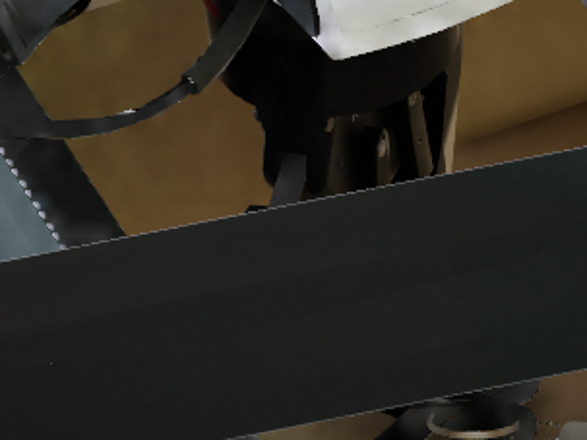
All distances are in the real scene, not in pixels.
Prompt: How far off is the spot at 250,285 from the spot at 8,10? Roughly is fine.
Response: About 0.8 meters

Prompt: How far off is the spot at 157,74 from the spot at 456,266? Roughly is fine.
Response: About 0.9 meters

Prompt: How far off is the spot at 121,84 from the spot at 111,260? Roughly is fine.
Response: About 0.9 meters

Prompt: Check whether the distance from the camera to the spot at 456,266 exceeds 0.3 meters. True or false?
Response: True

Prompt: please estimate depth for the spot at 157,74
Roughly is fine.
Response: About 1.6 meters

